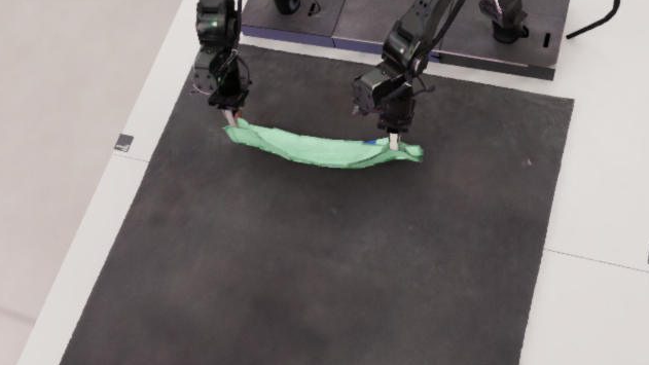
depth to the shirt at (350, 157):
1.56 m
lens-to-point (423, 46) distance:
1.25 m
point (514, 40) distance from viewpoint:
1.56 m
